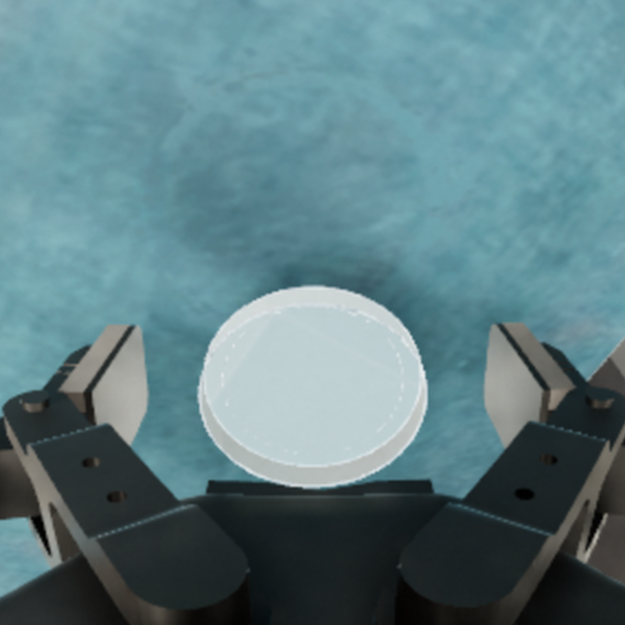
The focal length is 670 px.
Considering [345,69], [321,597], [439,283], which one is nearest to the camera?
[321,597]

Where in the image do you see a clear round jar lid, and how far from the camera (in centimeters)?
(316, 358), 17.8 centimeters

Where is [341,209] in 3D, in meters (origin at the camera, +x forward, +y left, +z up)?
(0.160, -0.007, 0.025)

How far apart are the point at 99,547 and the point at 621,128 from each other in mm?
148

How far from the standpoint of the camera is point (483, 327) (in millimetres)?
176

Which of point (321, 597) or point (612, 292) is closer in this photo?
point (321, 597)

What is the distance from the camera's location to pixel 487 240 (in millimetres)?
164

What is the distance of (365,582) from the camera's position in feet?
0.232

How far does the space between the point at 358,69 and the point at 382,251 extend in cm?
4.5

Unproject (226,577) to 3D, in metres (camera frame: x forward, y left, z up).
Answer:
(0.060, 0.008, -0.025)

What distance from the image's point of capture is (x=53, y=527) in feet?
0.284

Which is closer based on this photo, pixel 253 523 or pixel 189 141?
pixel 253 523

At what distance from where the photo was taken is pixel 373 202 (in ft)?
0.523

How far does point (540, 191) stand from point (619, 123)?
0.027 meters

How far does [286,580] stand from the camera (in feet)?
0.234

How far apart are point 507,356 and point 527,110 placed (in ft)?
0.193

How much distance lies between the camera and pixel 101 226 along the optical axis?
0.162 meters

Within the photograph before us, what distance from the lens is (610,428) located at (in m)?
0.098
